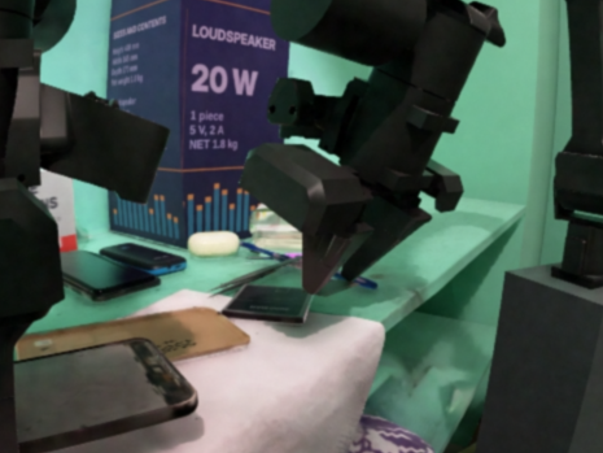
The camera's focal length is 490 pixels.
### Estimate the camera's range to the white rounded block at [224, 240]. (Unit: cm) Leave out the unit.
54.7

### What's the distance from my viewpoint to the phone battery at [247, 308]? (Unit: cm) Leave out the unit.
37.5

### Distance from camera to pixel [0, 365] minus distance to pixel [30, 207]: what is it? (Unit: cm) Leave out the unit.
2.7

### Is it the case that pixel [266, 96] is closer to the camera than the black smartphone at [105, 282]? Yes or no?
No.

